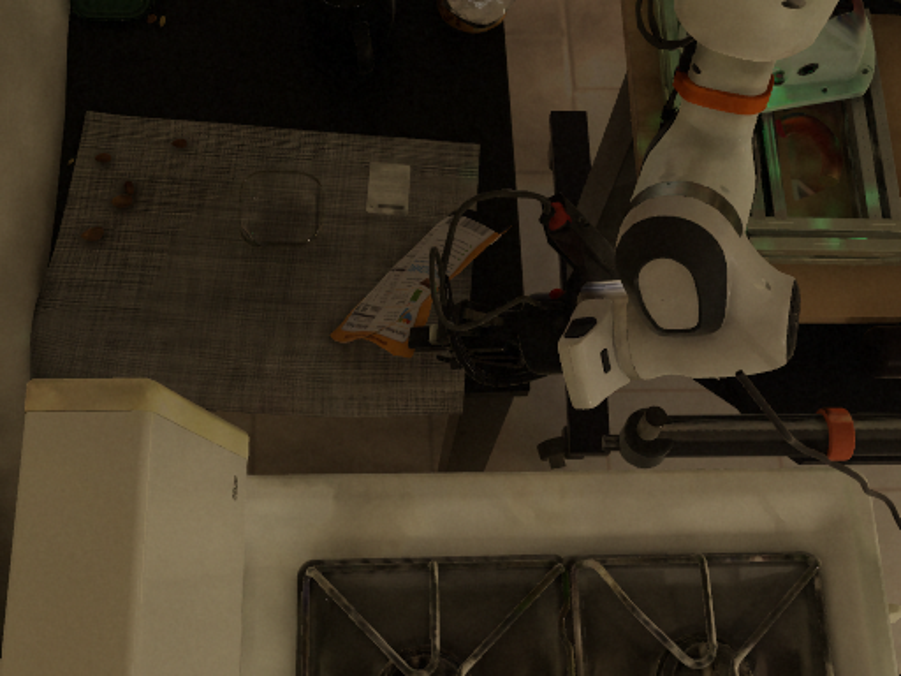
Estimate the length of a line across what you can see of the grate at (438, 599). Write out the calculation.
Real size ≈ 8.1 cm
Opposite edges: (438, 562), (438, 664)
Apparent size = 664 - 562 = 102 px
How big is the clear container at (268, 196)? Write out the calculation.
Real size ≈ 9.2 cm
Opposite edges: (238, 209), (325, 209)
Apparent size = 325 - 238 = 87 px
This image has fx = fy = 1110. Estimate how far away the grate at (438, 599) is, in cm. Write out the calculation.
Distance from the camera = focal length × real size / apparent size = 1110 × 8.1 / 102 = 88.1 cm
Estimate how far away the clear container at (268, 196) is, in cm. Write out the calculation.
Distance from the camera = focal length × real size / apparent size = 1110 × 9.2 / 87 = 117.4 cm
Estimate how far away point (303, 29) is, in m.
1.296
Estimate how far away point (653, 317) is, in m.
0.876
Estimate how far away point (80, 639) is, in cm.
63.9
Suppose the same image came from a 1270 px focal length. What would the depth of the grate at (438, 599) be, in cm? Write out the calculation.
Distance from the camera = focal length × real size / apparent size = 1270 × 8.1 / 102 = 100.9 cm
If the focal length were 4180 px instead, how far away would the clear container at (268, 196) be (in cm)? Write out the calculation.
Distance from the camera = focal length × real size / apparent size = 4180 × 9.2 / 87 = 442.0 cm
